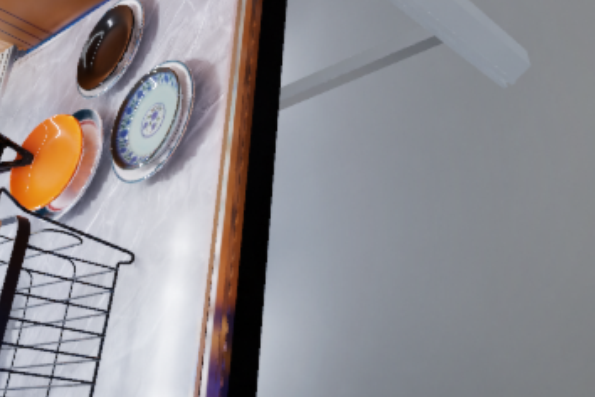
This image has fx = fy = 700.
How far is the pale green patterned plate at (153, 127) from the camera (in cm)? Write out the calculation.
Actual span: about 15.0 cm
Edges: (121, 169), (171, 69)
Span in the image = sqrt((171 - 121)^2 + (169 - 69)^2) = 112 px
Depth = focal length * actual span / span in the image = 700 * 15.0 / 112 = 93.8 cm
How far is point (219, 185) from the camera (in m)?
0.85
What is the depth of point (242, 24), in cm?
96.1
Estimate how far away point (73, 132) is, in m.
1.07
